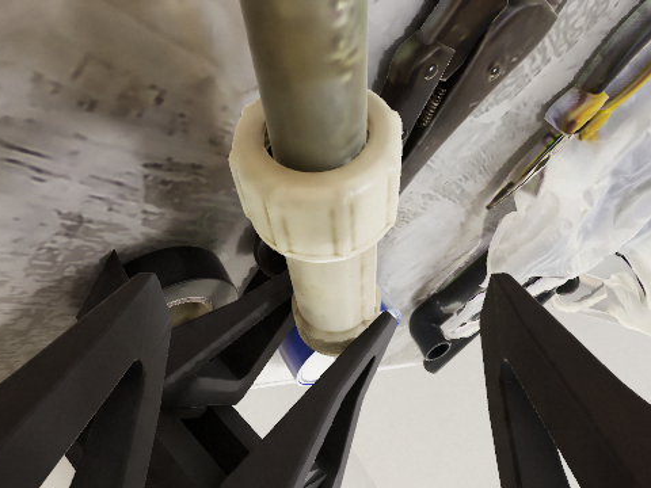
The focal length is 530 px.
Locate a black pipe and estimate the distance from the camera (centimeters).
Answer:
(434,313), 44.5 centimeters

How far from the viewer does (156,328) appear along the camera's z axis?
0.314 feet

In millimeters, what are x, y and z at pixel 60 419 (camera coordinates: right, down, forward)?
(-32, 21, 66)

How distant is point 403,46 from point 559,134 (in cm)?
16.4

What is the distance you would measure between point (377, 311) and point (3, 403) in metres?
0.130

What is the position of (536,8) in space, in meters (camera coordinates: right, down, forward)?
(0.082, -0.092, 0.203)

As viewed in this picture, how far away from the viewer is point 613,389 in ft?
0.200

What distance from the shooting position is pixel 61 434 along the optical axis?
0.218 ft

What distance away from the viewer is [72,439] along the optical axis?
0.069 m

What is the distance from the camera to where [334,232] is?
0.115 metres

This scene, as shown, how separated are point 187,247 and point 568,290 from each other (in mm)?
435

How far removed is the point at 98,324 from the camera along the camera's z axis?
78 millimetres

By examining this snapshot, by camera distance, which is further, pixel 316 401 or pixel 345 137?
pixel 316 401

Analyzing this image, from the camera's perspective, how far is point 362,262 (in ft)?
0.470

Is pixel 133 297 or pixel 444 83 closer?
pixel 133 297

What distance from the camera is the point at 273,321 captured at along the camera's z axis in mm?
209

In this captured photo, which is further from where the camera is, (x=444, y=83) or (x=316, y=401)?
(x=444, y=83)

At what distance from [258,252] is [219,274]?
2.1cm

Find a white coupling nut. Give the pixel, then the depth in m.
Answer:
(294, 208), 0.108 m
